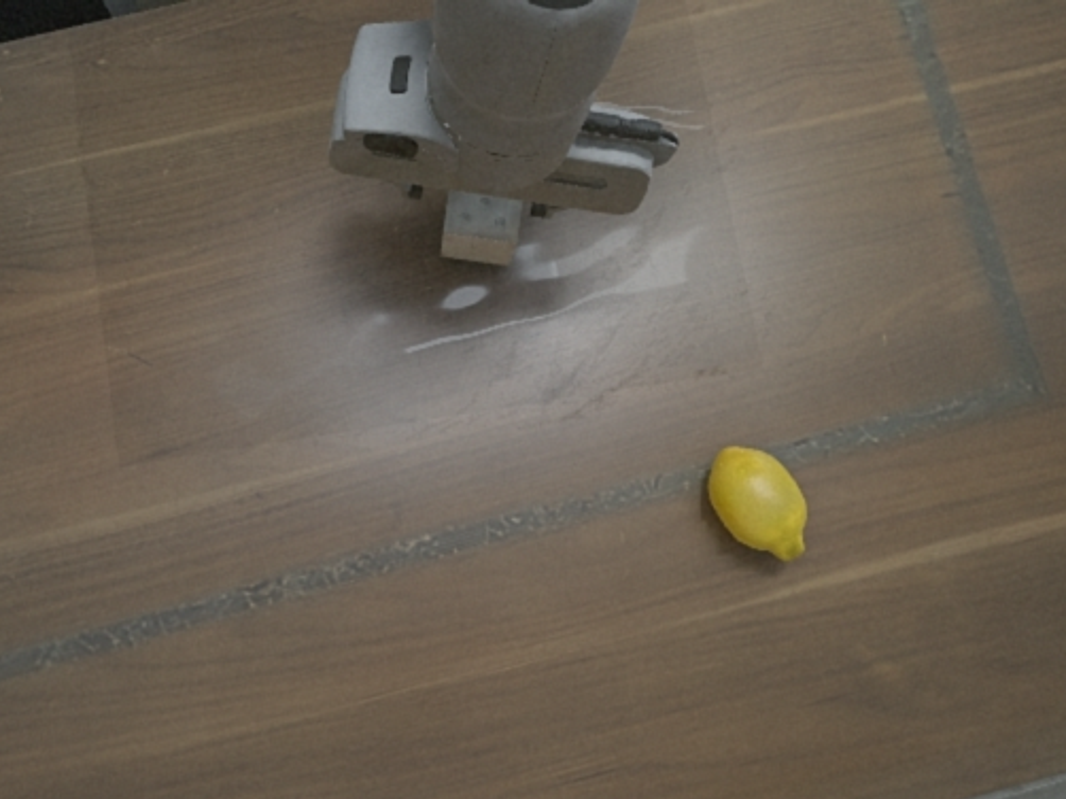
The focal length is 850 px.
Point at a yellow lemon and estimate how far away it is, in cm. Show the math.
Pixel: (757, 519)
Endpoints: (720, 450), (798, 554)
Span in pixels = √((798 - 720)² + (554 - 450)²) = 130 px
True span ≈ 8.7 cm
Depth = focal length · true span / span in pixels = 850 · 8.7 / 130 = 56.9 cm
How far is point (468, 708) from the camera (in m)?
0.62
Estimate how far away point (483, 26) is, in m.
0.34
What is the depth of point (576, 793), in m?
0.61
